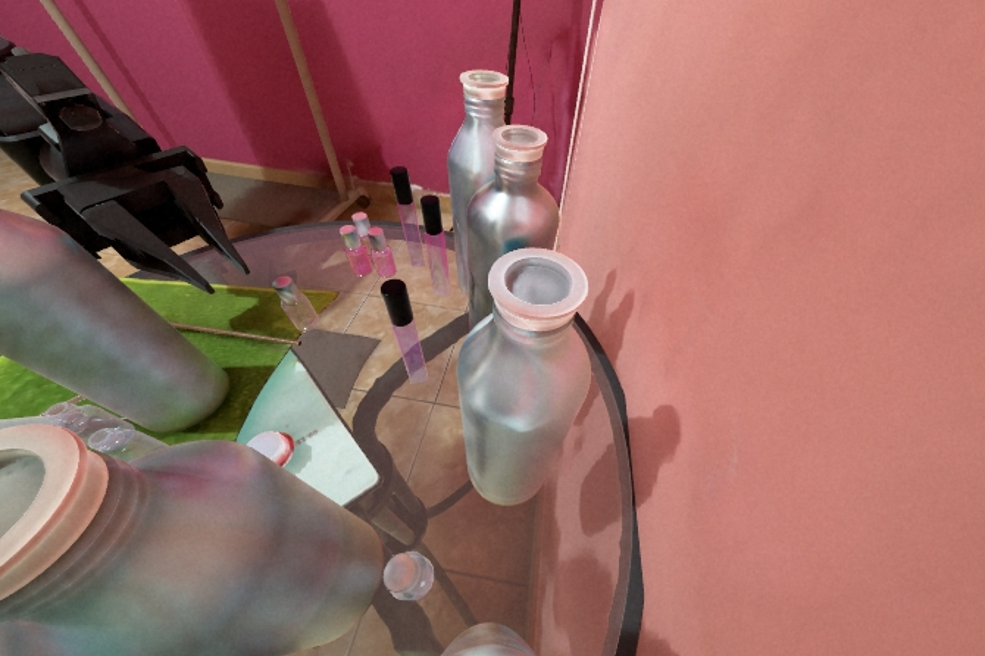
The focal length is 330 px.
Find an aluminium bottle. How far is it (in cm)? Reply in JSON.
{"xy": [47, 300], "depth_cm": 17.9}
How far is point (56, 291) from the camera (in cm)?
18.1
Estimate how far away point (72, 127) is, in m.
0.20
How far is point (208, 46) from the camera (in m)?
1.40
